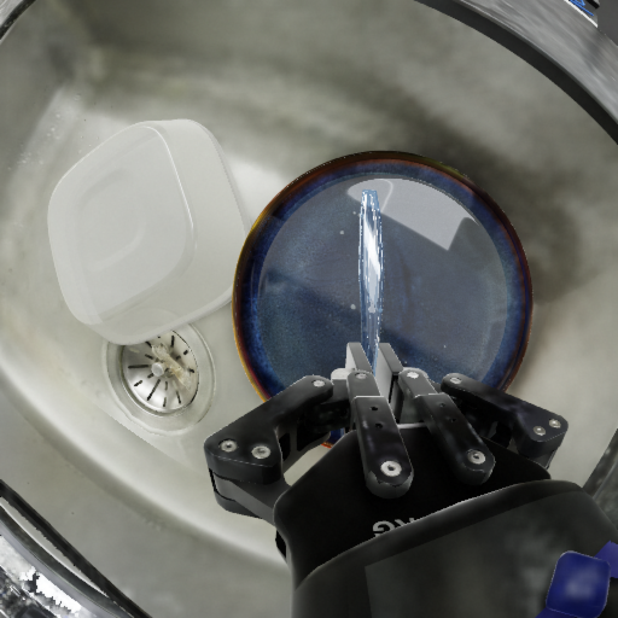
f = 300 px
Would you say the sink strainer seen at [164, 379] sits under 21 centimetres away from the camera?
No.
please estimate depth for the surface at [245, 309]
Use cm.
20.4
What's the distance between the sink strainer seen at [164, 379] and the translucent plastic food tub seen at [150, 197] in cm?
17.1
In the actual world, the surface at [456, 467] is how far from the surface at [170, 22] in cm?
32.8
